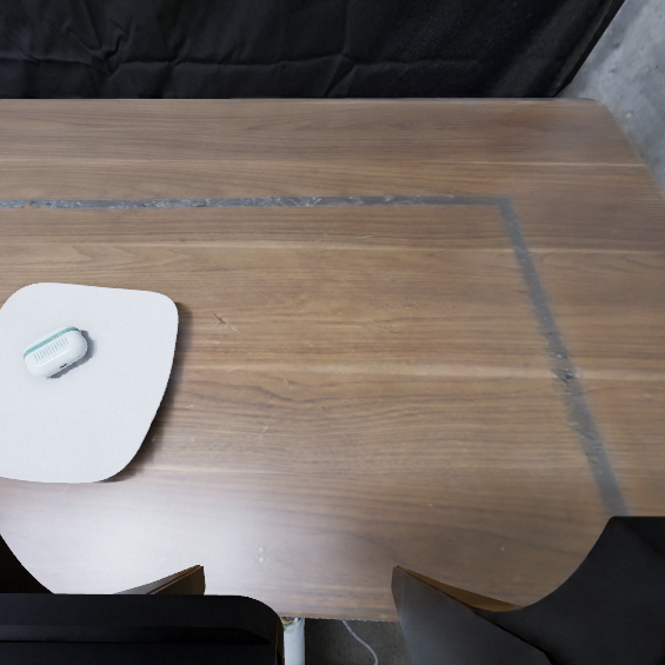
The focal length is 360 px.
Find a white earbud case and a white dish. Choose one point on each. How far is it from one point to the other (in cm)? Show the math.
White earbud case: at (48, 352), depth ≈ 37.3 cm
White dish: at (18, 434), depth ≈ 35.1 cm
Offset in the image plane ≈ 8.2 cm
Depth offset = 37.3 − 35.1 = 2.2 cm
Distance = √(offset in the image plane² + depth offset²) = √(8.2² + 2.2²) = 8.5 cm
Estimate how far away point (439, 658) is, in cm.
9.5
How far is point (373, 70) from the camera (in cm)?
60.7
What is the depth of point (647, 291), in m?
0.429
